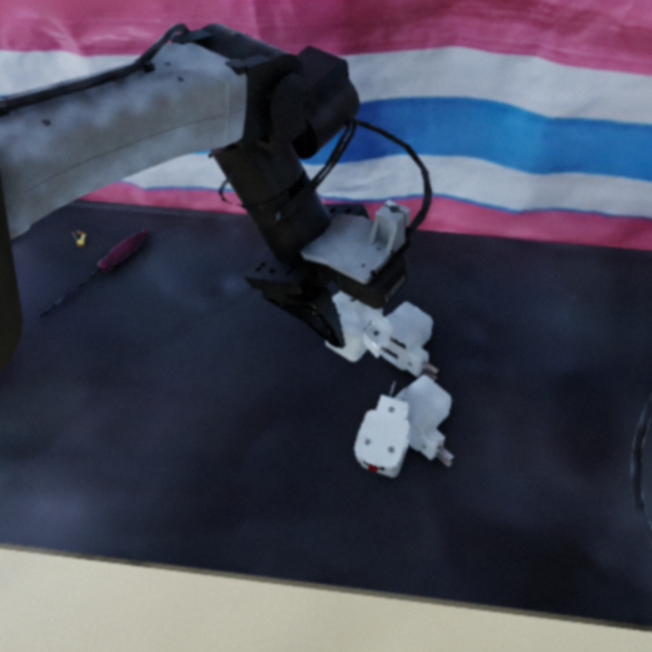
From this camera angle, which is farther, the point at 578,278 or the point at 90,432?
the point at 578,278

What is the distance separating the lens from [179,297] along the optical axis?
79.4 centimetres

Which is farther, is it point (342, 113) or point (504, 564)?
point (504, 564)

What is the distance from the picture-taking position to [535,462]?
0.666 meters

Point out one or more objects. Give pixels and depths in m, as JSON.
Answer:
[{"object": "small screwdriver", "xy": [117, 255], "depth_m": 0.815}, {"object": "white electrical fitting", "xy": [432, 405], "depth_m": 0.658}]

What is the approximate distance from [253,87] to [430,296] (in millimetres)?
385

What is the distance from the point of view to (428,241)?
827mm

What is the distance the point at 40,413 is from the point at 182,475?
0.532ft

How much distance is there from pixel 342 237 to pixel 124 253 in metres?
0.363

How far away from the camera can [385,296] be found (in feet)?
1.741

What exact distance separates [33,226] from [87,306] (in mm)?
153

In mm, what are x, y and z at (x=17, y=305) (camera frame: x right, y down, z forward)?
(-156, -11, 367)

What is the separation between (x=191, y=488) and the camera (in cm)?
66.7

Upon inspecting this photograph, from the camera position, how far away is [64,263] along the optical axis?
2.722ft

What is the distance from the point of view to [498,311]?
76.6 centimetres

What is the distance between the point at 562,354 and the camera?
2.399 feet

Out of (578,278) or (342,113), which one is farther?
(578,278)

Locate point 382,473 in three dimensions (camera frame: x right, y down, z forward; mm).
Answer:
(51, 134, 664)
